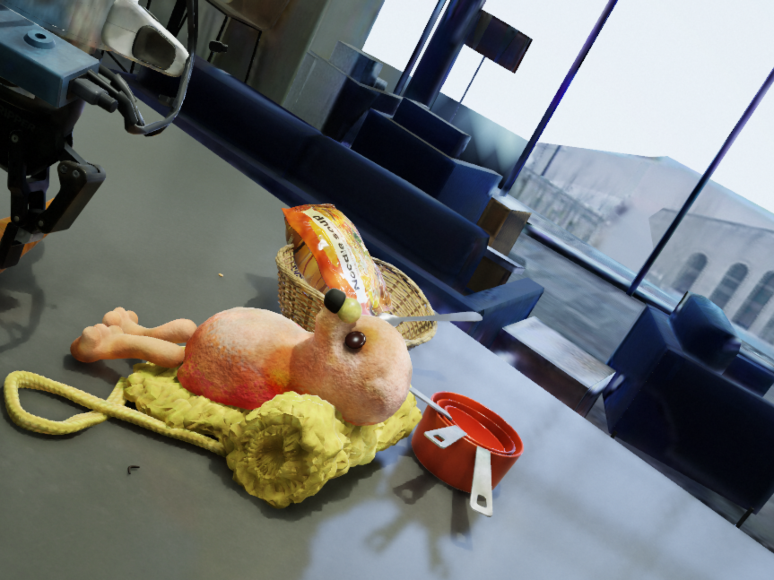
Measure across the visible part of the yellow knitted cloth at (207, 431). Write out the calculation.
Real size: about 25.5 cm
Endpoints: (5, 405), (374, 454)
Size in pixels = sqrt((374 - 5)^2 + (454 - 405)^2) = 372 px
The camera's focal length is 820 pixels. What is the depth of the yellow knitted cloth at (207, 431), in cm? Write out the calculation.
Depth = focal length * real size / size in pixels = 820 * 25.5 / 372 = 56.2 cm
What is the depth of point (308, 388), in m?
0.584
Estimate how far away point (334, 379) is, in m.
0.568
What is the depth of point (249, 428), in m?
0.553
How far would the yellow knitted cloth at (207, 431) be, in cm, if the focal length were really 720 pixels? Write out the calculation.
Depth = focal length * real size / size in pixels = 720 * 25.5 / 372 = 49.4 cm
